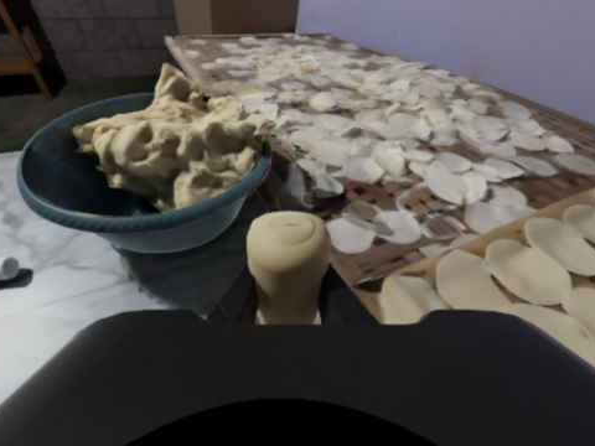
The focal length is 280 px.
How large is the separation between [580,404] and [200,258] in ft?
0.95

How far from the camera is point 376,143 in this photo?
15.42 inches

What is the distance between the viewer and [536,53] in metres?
0.55

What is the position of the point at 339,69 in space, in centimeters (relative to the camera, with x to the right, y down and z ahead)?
(9.1, -34.7, 63.2)

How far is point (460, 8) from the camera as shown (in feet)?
2.12

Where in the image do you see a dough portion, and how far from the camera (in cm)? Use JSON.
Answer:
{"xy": [278, 249], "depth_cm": 10.2}

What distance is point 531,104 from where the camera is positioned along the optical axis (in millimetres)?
539

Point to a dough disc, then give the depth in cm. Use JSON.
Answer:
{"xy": [585, 304], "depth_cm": 21.4}

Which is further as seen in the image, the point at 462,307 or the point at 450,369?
the point at 462,307

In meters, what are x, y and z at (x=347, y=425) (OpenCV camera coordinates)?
(0.003, 0.012, 0.017)

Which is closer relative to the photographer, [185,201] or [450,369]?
[450,369]

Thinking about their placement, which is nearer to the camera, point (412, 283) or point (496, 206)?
point (412, 283)

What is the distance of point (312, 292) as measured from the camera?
0.12 metres

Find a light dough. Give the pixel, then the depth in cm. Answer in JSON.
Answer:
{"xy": [151, 156], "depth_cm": 26.2}

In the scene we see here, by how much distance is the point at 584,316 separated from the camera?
20.7cm

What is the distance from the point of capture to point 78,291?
239 millimetres

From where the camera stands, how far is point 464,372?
18 millimetres

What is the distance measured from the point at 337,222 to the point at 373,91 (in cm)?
36.5

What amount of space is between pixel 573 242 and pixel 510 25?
1.805ft

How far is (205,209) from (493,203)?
1.022 feet
